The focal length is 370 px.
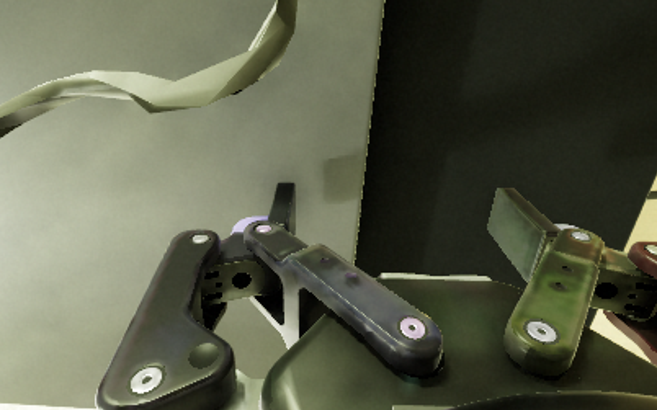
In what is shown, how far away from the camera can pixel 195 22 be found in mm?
134

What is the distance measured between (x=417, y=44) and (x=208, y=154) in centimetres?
10.3

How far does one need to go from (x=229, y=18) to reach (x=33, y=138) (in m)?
0.102

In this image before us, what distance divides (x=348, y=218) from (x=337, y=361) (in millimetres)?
103

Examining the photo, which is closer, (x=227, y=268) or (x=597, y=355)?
(x=597, y=355)

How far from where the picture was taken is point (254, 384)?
7.6 centimetres

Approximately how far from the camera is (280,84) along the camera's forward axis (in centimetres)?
14.5

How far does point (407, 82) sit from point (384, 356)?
129 millimetres

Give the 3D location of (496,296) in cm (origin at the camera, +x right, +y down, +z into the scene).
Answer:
(4.2, 2.3, 9.4)

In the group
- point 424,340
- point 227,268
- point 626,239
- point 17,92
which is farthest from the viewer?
point 626,239

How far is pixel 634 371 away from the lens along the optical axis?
0.075 m

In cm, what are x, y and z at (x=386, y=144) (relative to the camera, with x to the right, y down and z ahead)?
(2.8, -3.0, 18.0)

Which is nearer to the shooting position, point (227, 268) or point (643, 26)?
point (227, 268)

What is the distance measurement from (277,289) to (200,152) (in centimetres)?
7.4

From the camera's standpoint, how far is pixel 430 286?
9.6 centimetres

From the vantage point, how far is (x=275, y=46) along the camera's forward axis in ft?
0.159

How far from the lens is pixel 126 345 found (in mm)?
72

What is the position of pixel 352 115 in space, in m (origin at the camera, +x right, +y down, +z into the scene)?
(0.010, -0.037, 0.151)

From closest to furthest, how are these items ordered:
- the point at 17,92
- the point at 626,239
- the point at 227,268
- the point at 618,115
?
the point at 227,268 → the point at 17,92 → the point at 618,115 → the point at 626,239

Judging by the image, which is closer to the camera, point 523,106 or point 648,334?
point 648,334

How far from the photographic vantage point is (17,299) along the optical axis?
198 millimetres

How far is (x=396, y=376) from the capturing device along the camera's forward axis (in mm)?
72

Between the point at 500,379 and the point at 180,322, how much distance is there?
65mm
